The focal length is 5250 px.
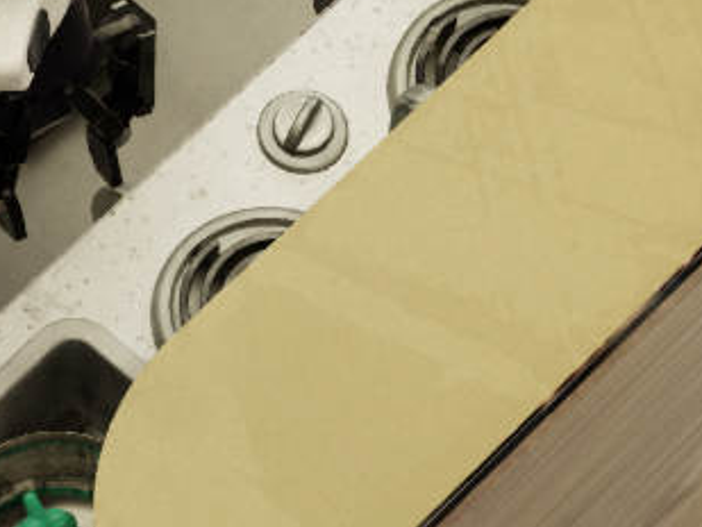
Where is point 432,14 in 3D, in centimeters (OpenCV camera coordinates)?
(4.8, -14.7, 309.2)

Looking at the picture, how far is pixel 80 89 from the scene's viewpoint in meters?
2.79

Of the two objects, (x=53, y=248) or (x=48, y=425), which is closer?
(x=48, y=425)

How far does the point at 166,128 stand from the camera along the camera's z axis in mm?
3714

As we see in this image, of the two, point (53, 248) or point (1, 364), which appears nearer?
point (1, 364)

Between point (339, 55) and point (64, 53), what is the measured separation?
386 millimetres

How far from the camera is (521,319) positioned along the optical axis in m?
2.54

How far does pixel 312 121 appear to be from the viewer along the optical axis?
305.5cm

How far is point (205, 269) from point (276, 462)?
0.53 metres

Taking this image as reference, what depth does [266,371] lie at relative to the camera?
2.52 meters

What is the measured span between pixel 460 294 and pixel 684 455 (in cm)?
27.6

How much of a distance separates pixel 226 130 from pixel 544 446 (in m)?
0.58

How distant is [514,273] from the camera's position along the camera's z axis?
2552mm

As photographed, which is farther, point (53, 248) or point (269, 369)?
point (53, 248)

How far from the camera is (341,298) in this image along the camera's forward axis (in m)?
2.54

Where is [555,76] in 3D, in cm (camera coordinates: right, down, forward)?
(10.2, -9.3, 260.5)

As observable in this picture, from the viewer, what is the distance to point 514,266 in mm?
2554
